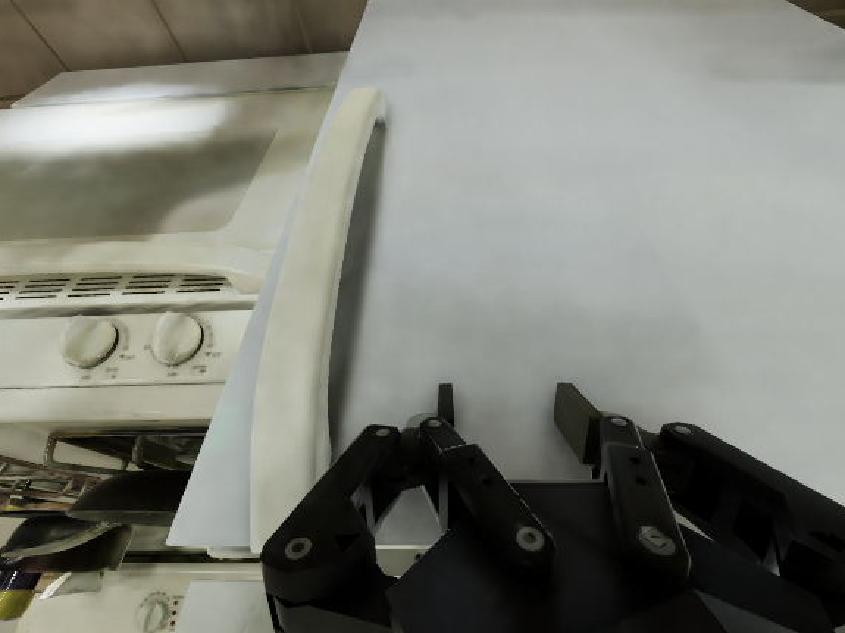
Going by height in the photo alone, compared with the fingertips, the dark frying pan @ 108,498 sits lower.
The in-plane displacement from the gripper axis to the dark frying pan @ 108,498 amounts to 34.1 cm left and 15.1 cm down.
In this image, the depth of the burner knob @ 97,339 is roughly 32.9 cm.
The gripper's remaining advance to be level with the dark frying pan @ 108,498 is 9.5 cm.
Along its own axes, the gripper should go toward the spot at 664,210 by 14.5 cm right and 10.0 cm up.
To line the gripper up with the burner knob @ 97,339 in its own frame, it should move 37.2 cm left and 1.6 cm down.
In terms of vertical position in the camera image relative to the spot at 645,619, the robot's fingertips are further up.
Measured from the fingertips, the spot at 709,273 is 17.7 cm away.
